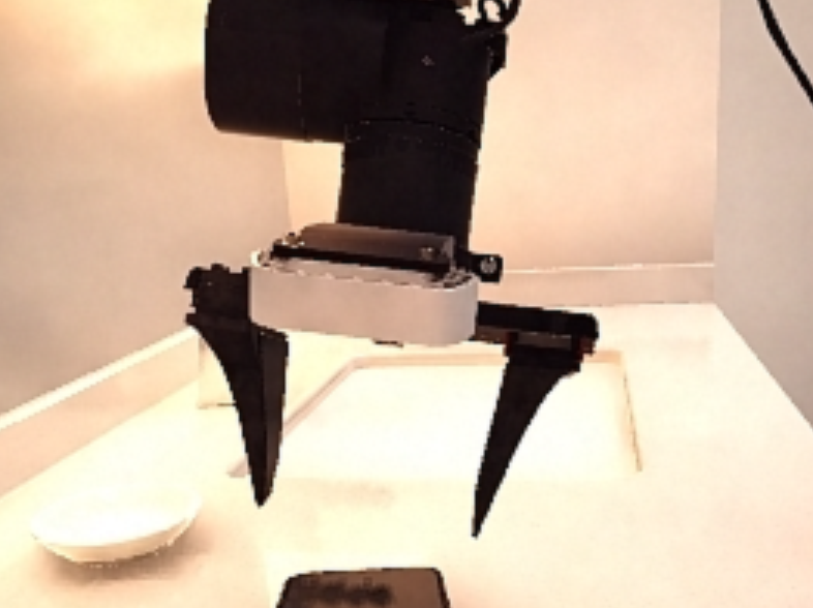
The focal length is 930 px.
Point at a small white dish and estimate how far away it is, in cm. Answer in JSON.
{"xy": [107, 510], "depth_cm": 60.5}
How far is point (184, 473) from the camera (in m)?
0.71
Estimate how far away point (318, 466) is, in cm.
75.8
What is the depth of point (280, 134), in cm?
39.2
